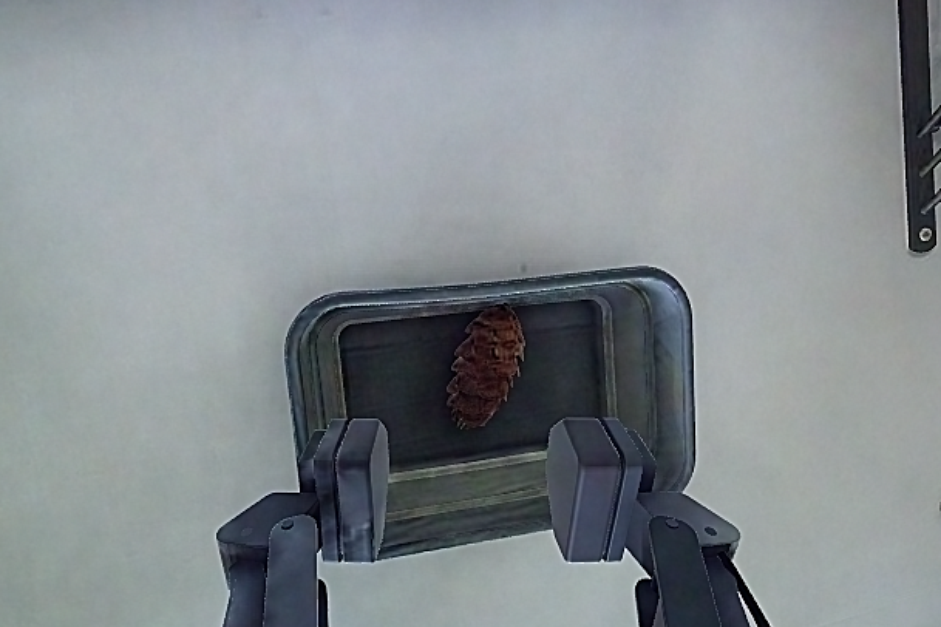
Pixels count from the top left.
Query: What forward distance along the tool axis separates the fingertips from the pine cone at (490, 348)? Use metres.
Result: The pine cone at (490, 348) is 0.066 metres ahead.
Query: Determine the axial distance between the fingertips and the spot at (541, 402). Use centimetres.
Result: Approximately 9.3 centimetres.
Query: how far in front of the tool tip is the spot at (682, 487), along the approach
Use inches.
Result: Around 1.4 inches forward.
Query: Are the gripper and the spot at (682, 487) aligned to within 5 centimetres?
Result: nope
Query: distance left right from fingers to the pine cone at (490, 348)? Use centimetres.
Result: I'd say 1.4 centimetres to the right.
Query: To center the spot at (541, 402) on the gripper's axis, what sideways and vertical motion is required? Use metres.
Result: Shift 0.047 metres to the right and 0.040 metres down.
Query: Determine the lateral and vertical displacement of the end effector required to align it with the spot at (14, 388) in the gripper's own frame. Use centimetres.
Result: In gripper coordinates, pointing the fingers straight at the spot at (14, 388) calls for a shift of 21.0 centimetres to the left and 1.2 centimetres down.
